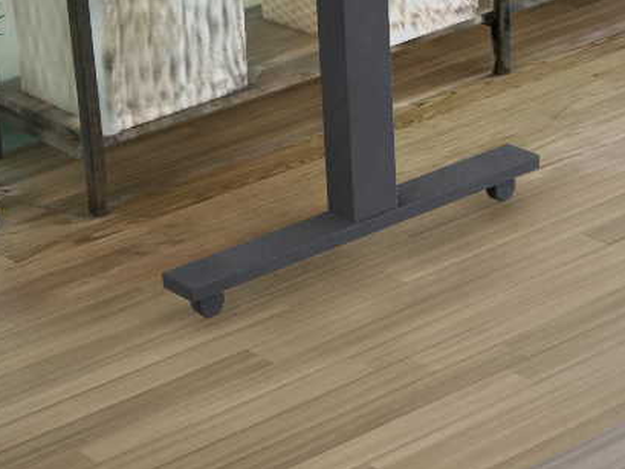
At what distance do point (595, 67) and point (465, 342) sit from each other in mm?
1090

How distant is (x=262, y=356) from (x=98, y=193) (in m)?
0.564

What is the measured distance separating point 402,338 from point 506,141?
724mm

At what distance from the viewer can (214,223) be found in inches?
128.73

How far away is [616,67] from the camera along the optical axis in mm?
3806

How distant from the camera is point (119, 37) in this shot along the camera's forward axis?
10.705ft

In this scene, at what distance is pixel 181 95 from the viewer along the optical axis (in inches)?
132.90

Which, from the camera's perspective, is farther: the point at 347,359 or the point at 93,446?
the point at 347,359

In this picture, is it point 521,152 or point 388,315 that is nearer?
point 388,315

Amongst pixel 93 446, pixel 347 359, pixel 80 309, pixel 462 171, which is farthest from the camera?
pixel 462 171

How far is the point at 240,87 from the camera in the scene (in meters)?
3.455

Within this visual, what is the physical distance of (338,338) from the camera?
289.4 centimetres

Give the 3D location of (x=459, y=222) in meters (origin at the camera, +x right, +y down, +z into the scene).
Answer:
(0.222, -0.019, 3.226)

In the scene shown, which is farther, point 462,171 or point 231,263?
point 462,171

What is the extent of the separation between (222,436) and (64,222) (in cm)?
74.7

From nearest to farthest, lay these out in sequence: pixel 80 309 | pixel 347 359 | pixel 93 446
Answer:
pixel 93 446, pixel 347 359, pixel 80 309

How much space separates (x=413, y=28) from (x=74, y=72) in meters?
0.624

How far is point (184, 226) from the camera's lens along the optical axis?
10.713ft

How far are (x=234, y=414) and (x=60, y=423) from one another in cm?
22.3

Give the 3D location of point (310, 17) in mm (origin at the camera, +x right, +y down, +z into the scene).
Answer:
(-3, -376, 3680)

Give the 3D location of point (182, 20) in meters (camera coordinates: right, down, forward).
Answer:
(-0.204, -0.336, 3.335)

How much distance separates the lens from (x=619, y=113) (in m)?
3.601

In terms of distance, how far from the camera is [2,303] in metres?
3.051
